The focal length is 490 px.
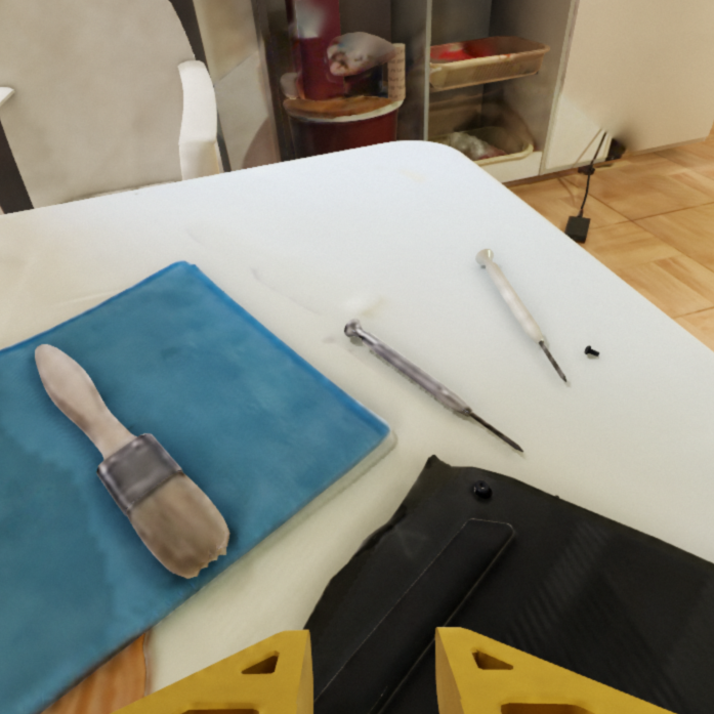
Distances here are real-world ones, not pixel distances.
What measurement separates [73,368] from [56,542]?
0.088 m

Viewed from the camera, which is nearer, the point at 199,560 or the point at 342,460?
the point at 199,560

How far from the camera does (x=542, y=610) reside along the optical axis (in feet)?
0.479

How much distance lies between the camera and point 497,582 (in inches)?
5.95

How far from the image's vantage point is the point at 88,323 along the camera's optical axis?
0.272m

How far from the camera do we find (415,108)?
5.228 ft

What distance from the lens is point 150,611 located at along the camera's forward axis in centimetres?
16.6

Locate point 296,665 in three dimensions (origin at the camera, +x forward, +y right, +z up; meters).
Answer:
(0.072, -0.009, -0.042)

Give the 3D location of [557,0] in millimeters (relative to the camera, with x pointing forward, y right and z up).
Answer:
(1494, 621, 1124)

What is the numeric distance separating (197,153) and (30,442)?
528 mm

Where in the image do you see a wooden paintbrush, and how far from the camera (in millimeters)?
(174, 500), 183 millimeters

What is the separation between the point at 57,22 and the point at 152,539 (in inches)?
42.81

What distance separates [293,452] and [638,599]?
0.401 feet

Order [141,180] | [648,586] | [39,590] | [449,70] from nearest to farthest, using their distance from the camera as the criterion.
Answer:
[648,586] → [39,590] → [141,180] → [449,70]

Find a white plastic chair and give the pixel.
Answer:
(109,92)

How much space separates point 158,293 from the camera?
29.1cm

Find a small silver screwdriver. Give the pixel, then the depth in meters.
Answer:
[494, 271], 0.287 meters

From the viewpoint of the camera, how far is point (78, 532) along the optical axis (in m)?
0.184

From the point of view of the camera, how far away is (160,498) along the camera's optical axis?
0.604 ft

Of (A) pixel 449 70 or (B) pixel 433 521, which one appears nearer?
(B) pixel 433 521
